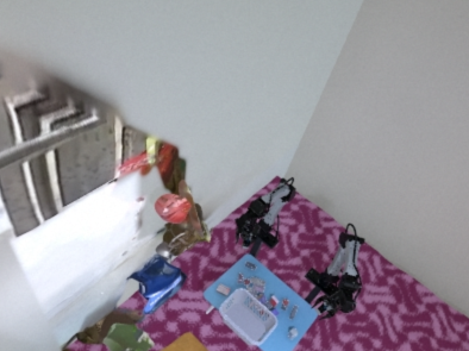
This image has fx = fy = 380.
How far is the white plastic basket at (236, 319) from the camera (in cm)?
195.4
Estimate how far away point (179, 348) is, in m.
2.184
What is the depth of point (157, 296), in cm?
225.1
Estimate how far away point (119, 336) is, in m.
1.911
